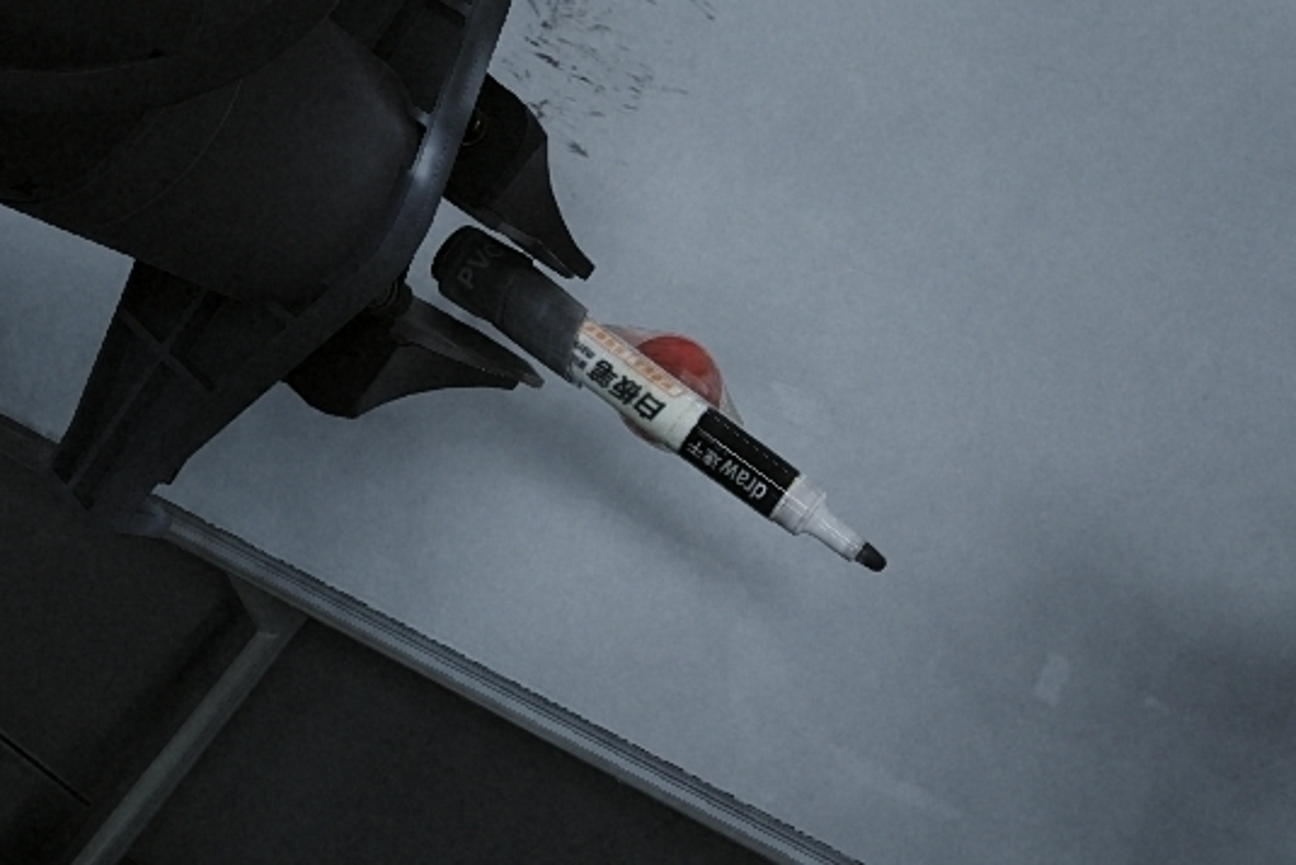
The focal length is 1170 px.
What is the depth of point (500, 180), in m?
0.237
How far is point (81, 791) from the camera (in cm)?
107.2
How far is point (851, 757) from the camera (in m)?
0.415
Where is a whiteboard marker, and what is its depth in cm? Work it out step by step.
Location: (529, 308)
Endpoints: (453, 233), (825, 504)
Size in pixels = √((825 − 453)² + (504 − 233)²) = 460 px
Real size ≈ 11.7 cm
Depth = focal length × real size ÷ size in pixels = 1170 × 11.7 ÷ 460 = 29.8 cm
